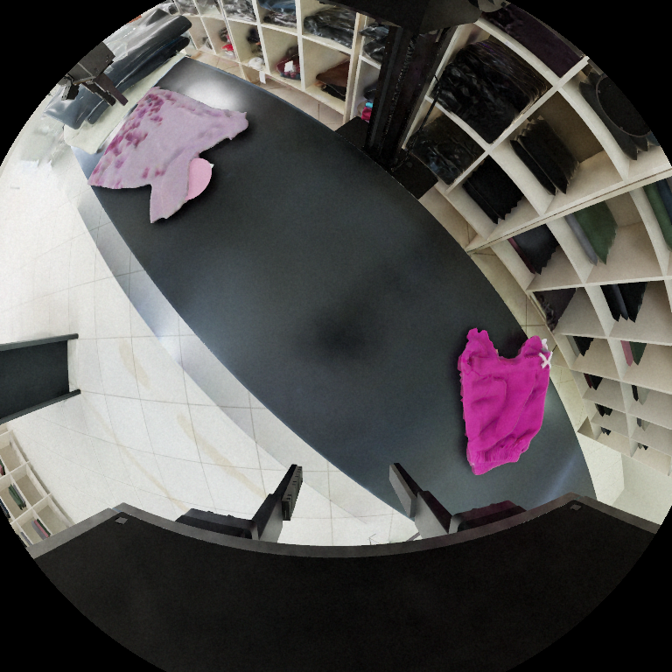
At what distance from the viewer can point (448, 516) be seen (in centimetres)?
7.8

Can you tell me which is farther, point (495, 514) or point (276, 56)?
point (276, 56)

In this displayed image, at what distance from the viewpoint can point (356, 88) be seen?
30.37 inches

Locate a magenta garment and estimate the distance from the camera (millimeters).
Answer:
[500, 389], 301 millimeters

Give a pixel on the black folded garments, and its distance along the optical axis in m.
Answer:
(539, 135), 0.518 m

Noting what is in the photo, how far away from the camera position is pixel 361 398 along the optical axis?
0.319 metres

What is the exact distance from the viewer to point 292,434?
140.0cm

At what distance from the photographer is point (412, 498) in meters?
0.106

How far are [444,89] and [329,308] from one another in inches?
35.87

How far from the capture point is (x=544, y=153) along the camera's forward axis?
0.527 meters

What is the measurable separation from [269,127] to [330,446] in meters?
0.456

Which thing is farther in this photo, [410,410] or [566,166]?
[566,166]

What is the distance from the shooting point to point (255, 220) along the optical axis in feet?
0.962

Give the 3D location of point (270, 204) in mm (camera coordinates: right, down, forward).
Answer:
(-82, -166, 291)

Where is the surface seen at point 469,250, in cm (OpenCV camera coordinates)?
(73.3, -46.9, 124.3)

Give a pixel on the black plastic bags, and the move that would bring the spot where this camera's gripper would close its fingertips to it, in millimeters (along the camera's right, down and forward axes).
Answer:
(485, 109), offset (473, -820, 349)

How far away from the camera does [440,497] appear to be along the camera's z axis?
0.340 m

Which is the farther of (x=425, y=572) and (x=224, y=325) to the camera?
(x=224, y=325)

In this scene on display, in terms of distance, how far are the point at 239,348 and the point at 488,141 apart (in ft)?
3.261

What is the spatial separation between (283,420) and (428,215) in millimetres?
325
